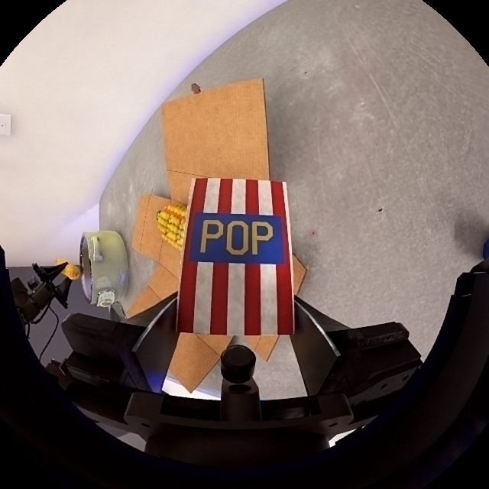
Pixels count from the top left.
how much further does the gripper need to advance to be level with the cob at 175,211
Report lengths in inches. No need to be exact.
About 9in along the axis.
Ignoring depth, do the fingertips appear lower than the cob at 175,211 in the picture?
Yes.
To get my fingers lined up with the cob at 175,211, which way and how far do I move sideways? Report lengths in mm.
About 107mm to the left, I think.
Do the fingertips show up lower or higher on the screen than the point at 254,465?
The fingertips are higher in the picture.
